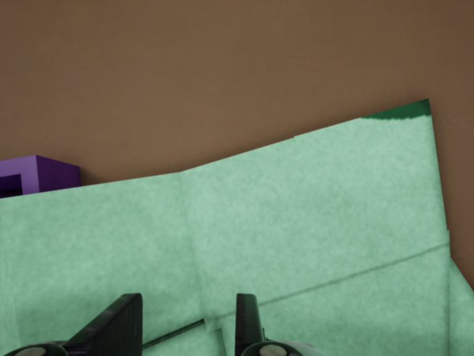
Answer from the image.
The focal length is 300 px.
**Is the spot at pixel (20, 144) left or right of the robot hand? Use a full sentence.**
The spot at pixel (20, 144) is positioned to the gripper's left.

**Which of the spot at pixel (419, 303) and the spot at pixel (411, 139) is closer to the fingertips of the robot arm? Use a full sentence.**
In the comparison of the spot at pixel (419, 303) and the spot at pixel (411, 139), the gripper's nearest is the spot at pixel (419, 303).

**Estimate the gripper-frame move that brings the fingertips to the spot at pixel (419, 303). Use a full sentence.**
The hand-frame displacement from the fingertips to the spot at pixel (419, 303) is 111 mm right, 13 mm down and 62 mm forward.

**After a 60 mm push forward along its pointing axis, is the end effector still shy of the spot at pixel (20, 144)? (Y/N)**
Y

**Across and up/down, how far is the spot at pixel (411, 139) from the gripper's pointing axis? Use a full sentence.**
To line the gripper up with the spot at pixel (411, 139) in its own frame, it should move 113 mm right and 74 mm up.

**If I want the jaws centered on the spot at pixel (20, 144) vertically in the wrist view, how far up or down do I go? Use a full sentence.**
Seen from the wrist camera, the spot at pixel (20, 144) sits off the gripper axis vertically, at 75 mm up.

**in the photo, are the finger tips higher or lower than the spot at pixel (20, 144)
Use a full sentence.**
In the photo, the finger tips appear lower than the spot at pixel (20, 144).

